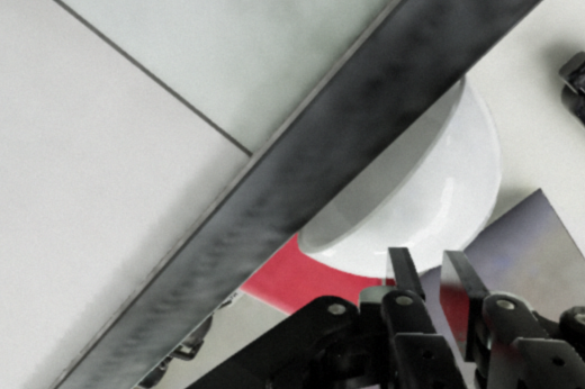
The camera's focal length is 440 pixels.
Input: Tell me how much farther the gripper must advance to line up with the point at (80,213). Give it in mm.
Output: 83mm
Input: Looking at the gripper, is the point at (80,213) off to its left or its right?
Output: left
